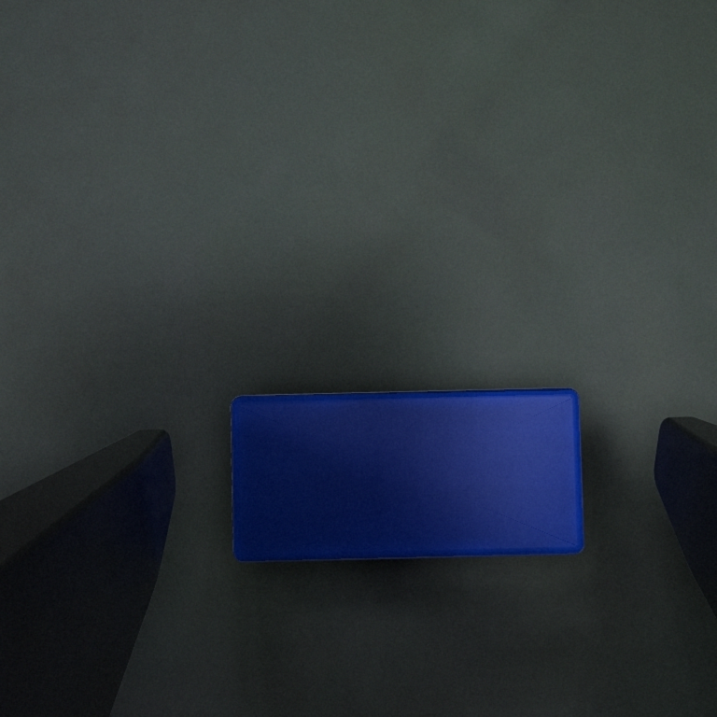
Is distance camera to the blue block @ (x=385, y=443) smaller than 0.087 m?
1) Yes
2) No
2)

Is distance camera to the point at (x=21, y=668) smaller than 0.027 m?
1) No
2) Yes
1)

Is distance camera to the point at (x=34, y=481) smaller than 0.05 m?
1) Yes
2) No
2)

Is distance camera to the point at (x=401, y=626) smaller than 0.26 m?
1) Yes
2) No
1)

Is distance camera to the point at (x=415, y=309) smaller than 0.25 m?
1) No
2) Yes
2)

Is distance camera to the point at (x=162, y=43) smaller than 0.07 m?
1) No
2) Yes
1)

